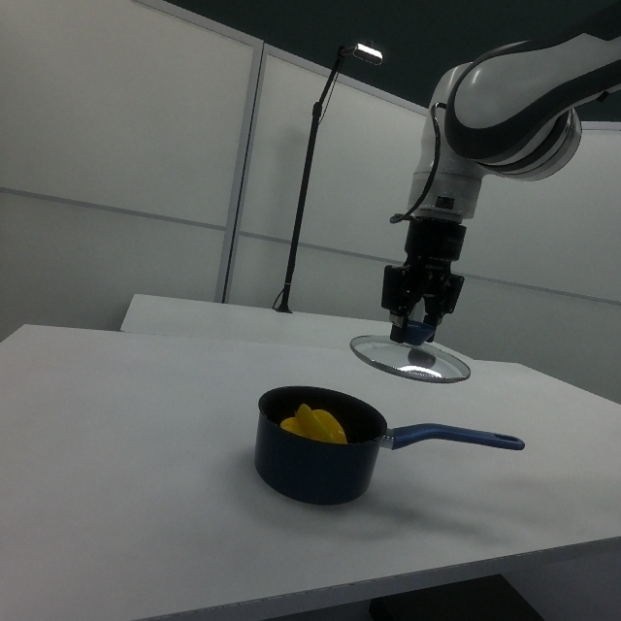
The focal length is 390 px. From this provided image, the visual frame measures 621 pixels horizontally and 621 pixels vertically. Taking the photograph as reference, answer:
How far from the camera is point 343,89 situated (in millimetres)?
1699

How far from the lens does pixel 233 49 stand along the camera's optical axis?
58.42 inches

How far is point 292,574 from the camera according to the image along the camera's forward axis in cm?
36.0

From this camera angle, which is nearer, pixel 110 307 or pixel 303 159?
pixel 110 307

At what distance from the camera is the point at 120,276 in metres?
1.506

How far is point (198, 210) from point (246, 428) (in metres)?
1.166

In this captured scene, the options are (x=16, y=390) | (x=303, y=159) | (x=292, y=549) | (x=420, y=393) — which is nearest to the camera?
(x=292, y=549)

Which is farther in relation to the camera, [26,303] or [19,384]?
[26,303]

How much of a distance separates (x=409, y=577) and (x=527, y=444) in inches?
19.05

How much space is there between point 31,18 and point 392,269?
59.81 inches

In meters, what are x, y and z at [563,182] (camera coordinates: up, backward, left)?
(0.574, -1.756, -1.138)

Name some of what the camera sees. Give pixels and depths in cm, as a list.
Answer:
- clear glass lid (411,352): 52.7 cm
- saucepan (324,473): 44.8 cm

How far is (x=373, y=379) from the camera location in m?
0.979

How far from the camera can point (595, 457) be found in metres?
0.751

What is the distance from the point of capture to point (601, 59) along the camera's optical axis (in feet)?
1.038

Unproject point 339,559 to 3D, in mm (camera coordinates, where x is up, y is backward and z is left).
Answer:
(-247, -388, -28)

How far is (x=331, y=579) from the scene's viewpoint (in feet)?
1.188

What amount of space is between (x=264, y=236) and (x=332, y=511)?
1.382 m
